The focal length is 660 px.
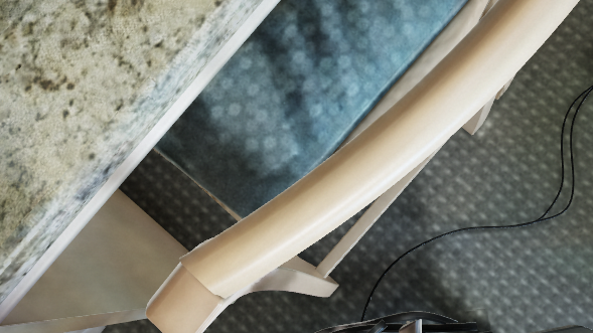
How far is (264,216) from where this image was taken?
0.321 meters

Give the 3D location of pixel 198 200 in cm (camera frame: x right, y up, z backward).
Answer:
(-20.5, -7.2, -139.2)

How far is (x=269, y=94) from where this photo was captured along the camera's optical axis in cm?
74.7

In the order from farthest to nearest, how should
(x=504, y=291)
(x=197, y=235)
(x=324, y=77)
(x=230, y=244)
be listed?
(x=197, y=235) > (x=504, y=291) > (x=324, y=77) > (x=230, y=244)

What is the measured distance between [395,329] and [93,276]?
0.360 metres

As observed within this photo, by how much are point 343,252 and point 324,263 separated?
38mm

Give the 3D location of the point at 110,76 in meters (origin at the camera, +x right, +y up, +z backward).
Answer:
(-0.118, 0.057, -0.419)

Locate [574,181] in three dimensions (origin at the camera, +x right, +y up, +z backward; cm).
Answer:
(54.6, -3.0, -130.8)

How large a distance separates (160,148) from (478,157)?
77.3 cm

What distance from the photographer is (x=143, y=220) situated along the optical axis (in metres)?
1.301

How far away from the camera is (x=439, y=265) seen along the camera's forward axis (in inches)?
51.72

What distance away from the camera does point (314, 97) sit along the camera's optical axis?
0.746 m

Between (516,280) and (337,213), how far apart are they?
107.5cm

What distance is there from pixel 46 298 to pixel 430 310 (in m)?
0.862

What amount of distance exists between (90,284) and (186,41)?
1.360 ft

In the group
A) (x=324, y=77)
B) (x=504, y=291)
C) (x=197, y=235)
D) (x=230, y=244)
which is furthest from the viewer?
(x=197, y=235)

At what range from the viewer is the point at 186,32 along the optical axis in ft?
1.372

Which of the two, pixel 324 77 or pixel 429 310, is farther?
pixel 429 310

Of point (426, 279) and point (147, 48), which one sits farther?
point (426, 279)

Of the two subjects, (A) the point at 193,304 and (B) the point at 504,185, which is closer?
(A) the point at 193,304

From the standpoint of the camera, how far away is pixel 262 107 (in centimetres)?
74.7

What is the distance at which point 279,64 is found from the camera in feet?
2.452

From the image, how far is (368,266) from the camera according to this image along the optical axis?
1329mm
